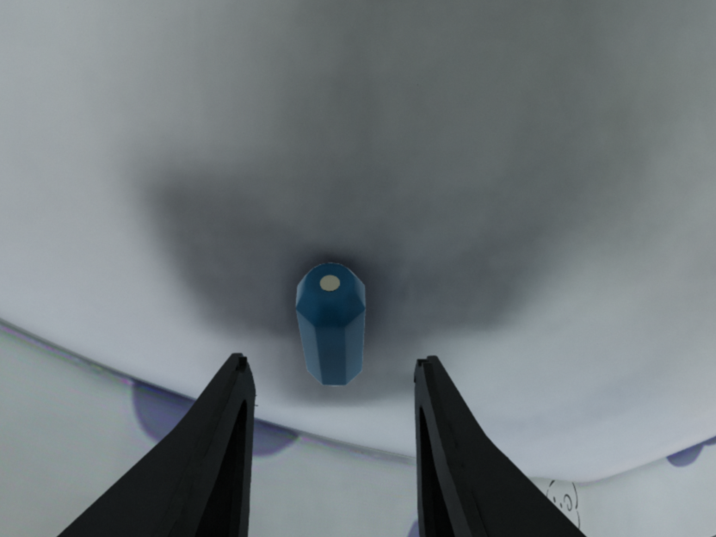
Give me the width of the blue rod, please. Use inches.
0.7 inches

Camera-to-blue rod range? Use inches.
4.6 inches

